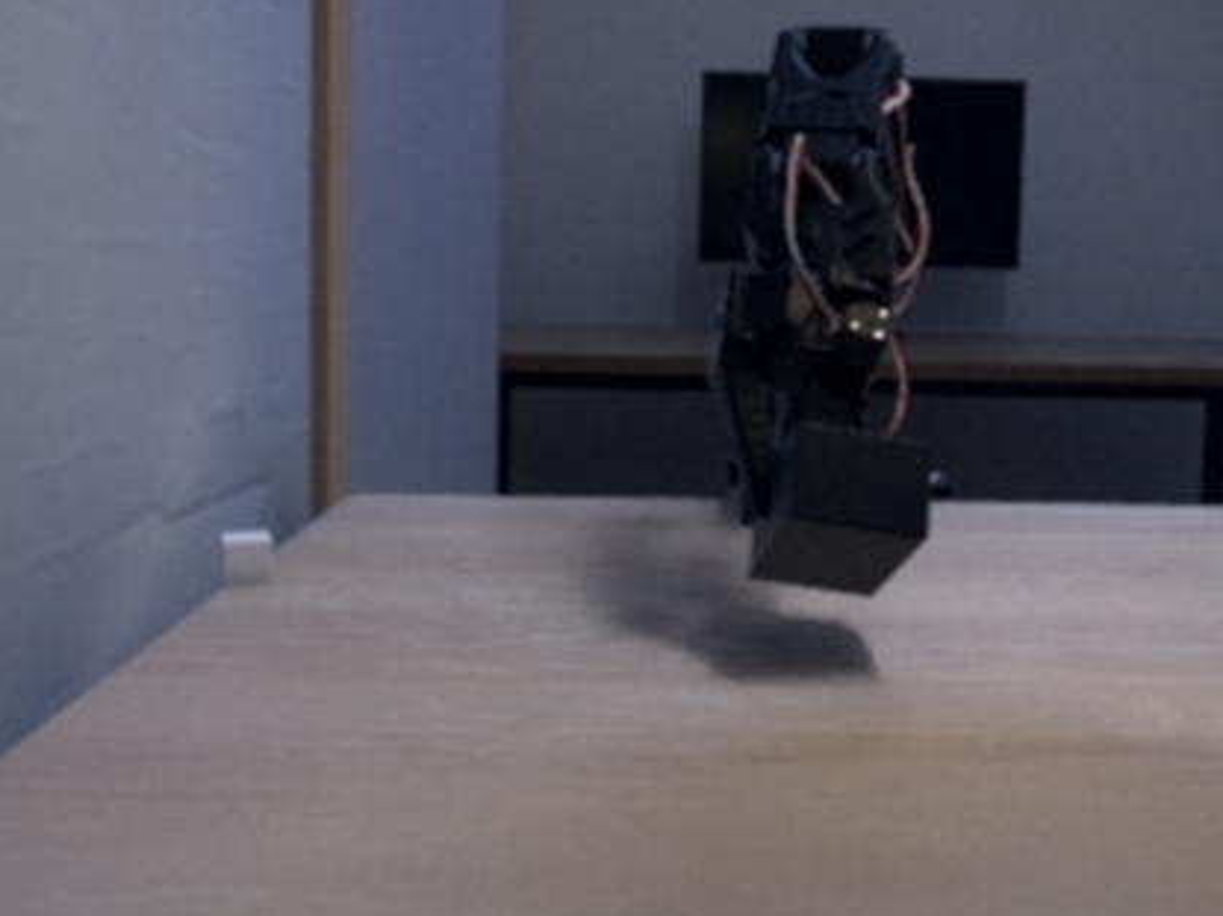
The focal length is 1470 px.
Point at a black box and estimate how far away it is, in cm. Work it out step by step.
Pixel: (844, 546)
Opposite edges: (772, 500), (930, 526)
Size in the image = √((930 − 772)² + (526 − 500)²) = 160 px
Physical size ≈ 5.9 cm
Depth = focal length × physical size ÷ size in the image = 1470 × 5.9 ÷ 160 = 54.2 cm
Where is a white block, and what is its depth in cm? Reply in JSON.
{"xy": [240, 561], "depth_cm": 63.0}
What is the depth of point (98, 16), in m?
0.621
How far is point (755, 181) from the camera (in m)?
0.621
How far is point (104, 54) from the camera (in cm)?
62.8
